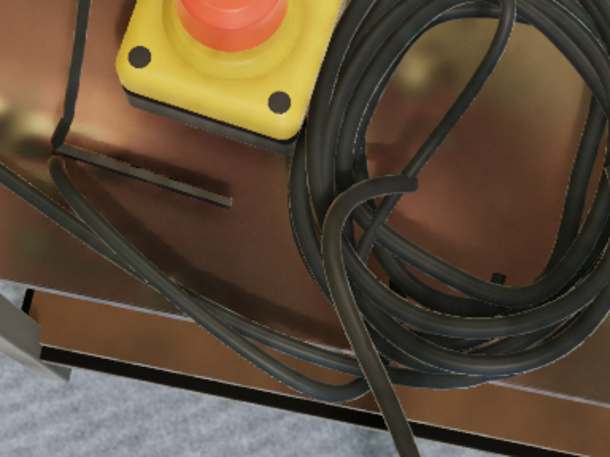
Query: Can you estimate how far the surface at column 191, row 108 is from the emergency stop button at column 199, row 57? Measure in centimeters. Return JSON.
Result: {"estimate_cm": 2.9}
Query: Say the depth of the surface at column 321, row 345. Measure in centimeters. Return JSON.
Result: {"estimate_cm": 72.9}
Query: Find the depth of the surface at column 91, row 310. Measure in centimeters. Return JSON.
Result: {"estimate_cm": 116.5}
Query: Is the distance from the camera to the surface at column 237, row 419 greater than the distance to the emergency stop button at column 199, row 57? Return JSON.
Result: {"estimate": true}
Query: I want to know how far the surface at column 288, row 211 is from the camera. Measure in centimeters. Return JSON.
Result: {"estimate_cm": 72.7}
Query: Find the distance between the surface at column 237, row 419 and the surface at column 131, row 70. Measure in centimeters. Return JSON.
Result: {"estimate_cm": 64.7}
Query: Straight-line distance, the surface at column 369, row 159 to the surface at column 321, row 345? Measure in centimeters. Return JSON.
Result: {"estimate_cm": 7.9}
